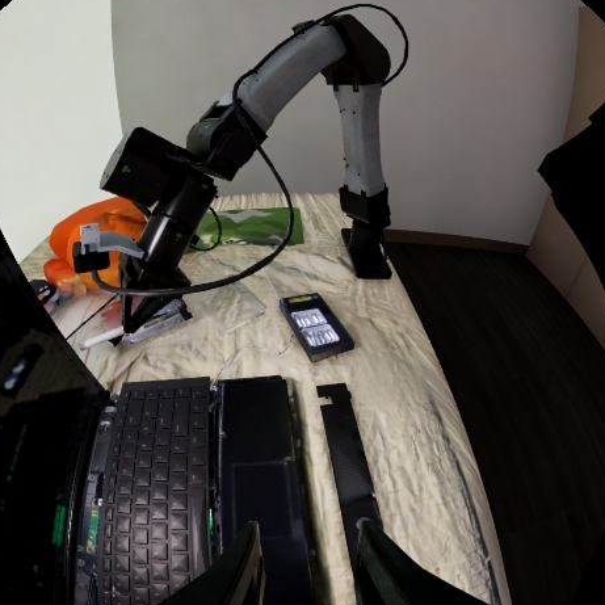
Given the black keyboard @ 162,478 and the black speaker cover strip @ 347,449, the farther one from the lens is the black speaker cover strip.
The camera sees the spot at pixel 563,347 at a depth of 1061 mm.
A string stretched from the black speaker cover strip @ 347,449 to the black keyboard @ 162,478 would measure 195 mm.
Ranking the spot at pixel 217,256 and the black bit case @ 322,335 by depth, the farther comes out as the spot at pixel 217,256.
From the camera's viewpoint, the farther of the spot at pixel 570,333 and the spot at pixel 38,274 is the spot at pixel 570,333.
